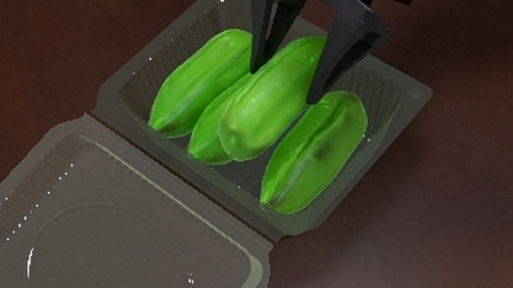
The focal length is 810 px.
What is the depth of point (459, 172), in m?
0.645
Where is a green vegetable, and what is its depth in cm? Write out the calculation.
Position in the image: (259, 98)
Edge pixels: (254, 74), (298, 116)
Span in pixels = √((298 − 254)² + (116 − 74)²) = 61 px
True span ≈ 4.5 cm
Depth = focal length × true span / span in pixels = 810 × 4.5 / 61 = 59.8 cm
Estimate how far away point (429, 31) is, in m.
0.742
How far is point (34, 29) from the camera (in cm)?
78.4
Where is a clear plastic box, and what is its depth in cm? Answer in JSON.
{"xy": [92, 271], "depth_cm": 59.8}
